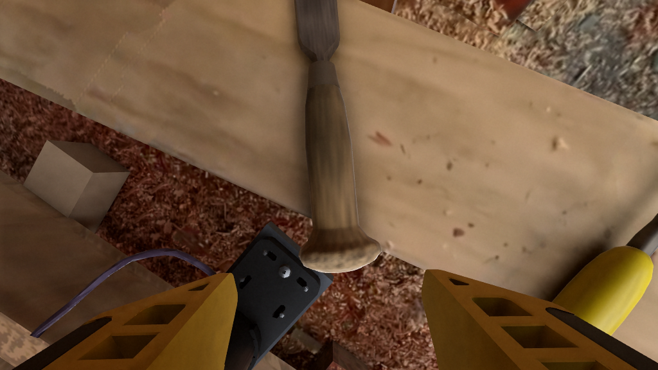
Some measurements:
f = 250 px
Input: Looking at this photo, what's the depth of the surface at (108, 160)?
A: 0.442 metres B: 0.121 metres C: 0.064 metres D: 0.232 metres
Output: A
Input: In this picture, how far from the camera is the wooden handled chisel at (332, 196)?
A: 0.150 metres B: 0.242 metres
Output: A
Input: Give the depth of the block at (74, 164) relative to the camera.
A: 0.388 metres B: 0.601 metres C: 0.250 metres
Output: A
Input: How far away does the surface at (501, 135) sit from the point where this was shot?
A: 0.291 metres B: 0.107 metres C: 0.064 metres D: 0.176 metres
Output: D
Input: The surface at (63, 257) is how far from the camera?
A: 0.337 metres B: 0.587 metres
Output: A
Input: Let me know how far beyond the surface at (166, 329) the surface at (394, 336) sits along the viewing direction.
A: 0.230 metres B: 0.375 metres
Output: B
